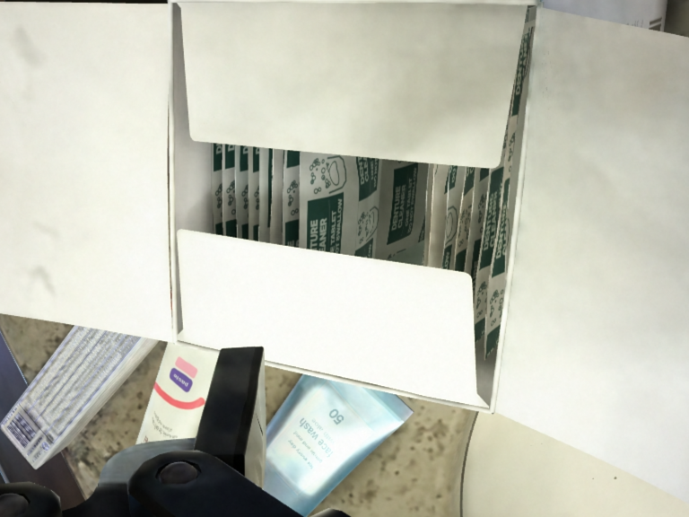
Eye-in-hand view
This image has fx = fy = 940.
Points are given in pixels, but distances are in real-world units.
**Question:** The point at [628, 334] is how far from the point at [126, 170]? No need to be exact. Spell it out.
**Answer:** Six inches.

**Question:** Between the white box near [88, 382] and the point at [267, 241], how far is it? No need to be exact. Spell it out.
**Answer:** Ten inches.

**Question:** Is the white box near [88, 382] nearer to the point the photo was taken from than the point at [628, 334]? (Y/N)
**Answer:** N.

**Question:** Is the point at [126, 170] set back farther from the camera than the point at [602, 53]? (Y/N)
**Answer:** Y.

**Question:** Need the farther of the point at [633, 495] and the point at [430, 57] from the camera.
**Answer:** The point at [633, 495].

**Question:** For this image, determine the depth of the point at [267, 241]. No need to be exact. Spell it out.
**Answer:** Eleven inches.

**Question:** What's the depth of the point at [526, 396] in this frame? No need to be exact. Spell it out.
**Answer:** Nine inches.

